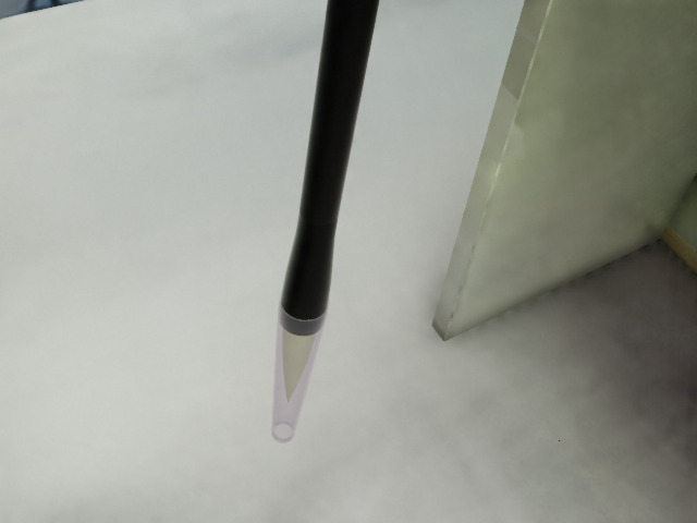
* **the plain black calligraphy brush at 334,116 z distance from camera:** 17 cm
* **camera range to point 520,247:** 37 cm
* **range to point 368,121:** 49 cm
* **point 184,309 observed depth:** 40 cm
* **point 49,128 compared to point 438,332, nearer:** point 438,332
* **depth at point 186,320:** 40 cm
